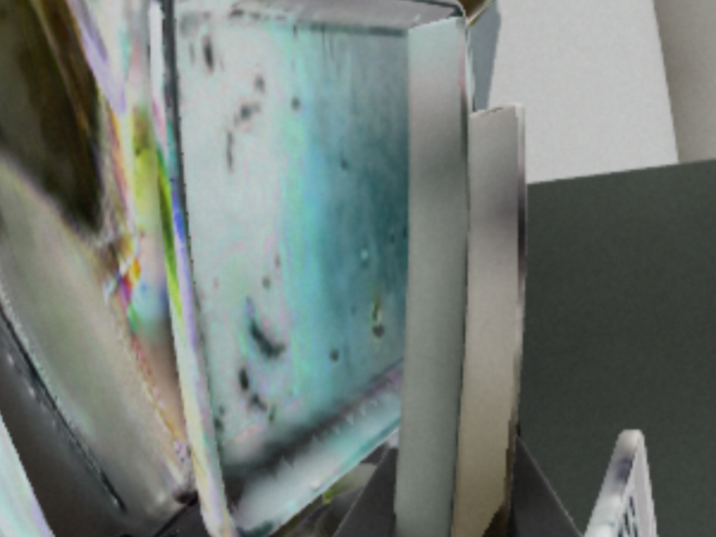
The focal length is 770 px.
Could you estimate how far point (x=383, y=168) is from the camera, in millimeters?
376 mm.
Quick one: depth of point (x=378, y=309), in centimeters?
Point (x=378, y=309) sits about 36.7 cm away.
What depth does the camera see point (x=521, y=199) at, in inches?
The depth is 3.6 in.
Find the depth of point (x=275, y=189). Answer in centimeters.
Point (x=275, y=189) sits about 29.6 cm away.
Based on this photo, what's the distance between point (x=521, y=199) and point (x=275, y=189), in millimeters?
~213 mm
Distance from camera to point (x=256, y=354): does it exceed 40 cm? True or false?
False
